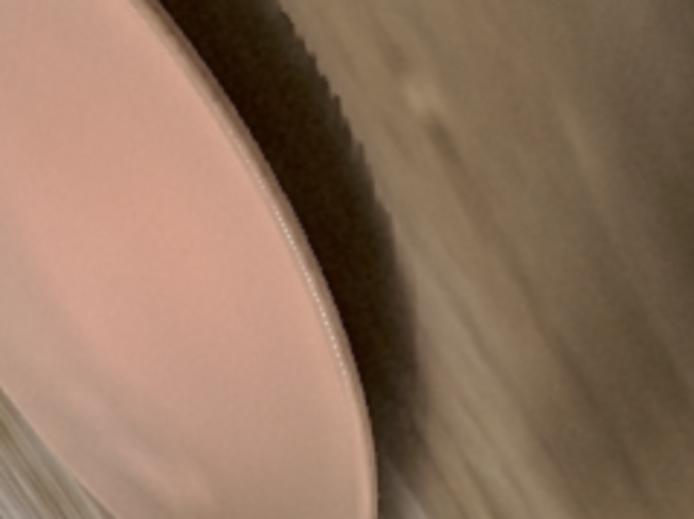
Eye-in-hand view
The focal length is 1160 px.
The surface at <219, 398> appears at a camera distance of 5.8 in.
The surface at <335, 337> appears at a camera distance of 4.1 in.
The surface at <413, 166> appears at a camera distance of 4.1 in.
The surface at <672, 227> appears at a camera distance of 3.3 in.
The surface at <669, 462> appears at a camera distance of 3.8 in.
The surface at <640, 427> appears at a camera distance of 3.8 in.
